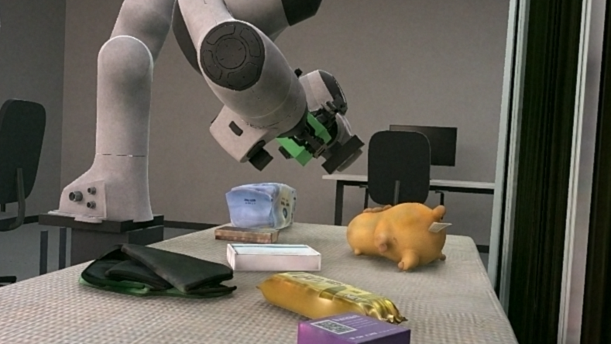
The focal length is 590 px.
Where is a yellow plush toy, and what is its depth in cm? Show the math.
Location: (410, 222)
Edges: (347, 237), (446, 237)
Apparent size = 446 - 347 = 99 px
Real size ~ 17.4 cm
Distance from the camera = focal length * real size / apparent size = 590 * 17.4 / 99 = 103.7 cm
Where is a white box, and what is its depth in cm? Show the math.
Location: (272, 261)
Edges: (226, 256), (321, 257)
Apparent size = sqrt((321 - 226)**2 + (257 - 256)**2) = 95 px
Real size ~ 14.8 cm
Distance from the camera = focal length * real size / apparent size = 590 * 14.8 / 95 = 91.9 cm
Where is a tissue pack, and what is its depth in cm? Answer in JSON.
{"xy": [276, 208], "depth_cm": 131.6}
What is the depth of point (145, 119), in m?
1.269
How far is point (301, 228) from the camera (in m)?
1.418
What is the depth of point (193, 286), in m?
0.668
